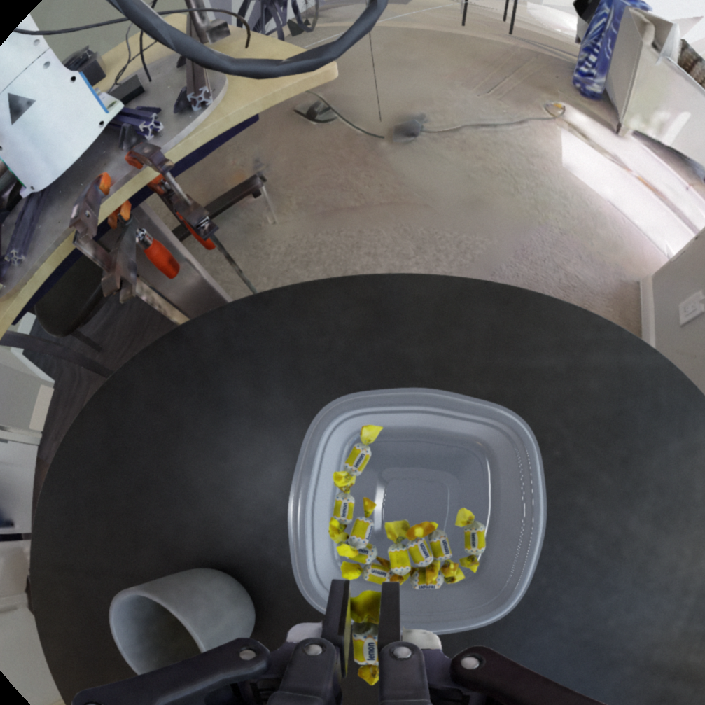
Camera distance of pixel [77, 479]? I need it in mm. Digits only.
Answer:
296
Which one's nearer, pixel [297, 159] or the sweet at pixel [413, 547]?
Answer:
sweet at pixel [413, 547]
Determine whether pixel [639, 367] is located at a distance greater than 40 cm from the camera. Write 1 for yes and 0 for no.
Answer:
0
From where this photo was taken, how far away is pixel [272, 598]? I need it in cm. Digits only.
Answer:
24.0
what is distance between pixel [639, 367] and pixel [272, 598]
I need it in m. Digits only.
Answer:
0.408
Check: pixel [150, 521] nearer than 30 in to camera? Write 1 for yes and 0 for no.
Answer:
1
